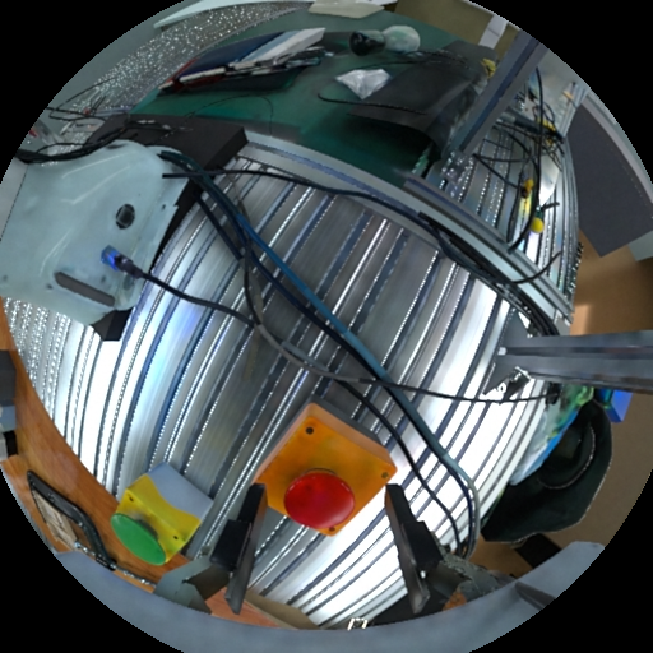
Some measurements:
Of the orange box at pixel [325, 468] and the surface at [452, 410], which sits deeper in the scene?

surface at [452, 410]

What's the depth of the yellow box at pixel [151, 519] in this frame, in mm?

123

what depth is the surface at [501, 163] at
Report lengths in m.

0.272

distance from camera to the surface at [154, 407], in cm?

19.5

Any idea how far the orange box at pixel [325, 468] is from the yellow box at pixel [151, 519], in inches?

6.6

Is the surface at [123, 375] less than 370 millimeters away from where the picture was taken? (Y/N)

Y

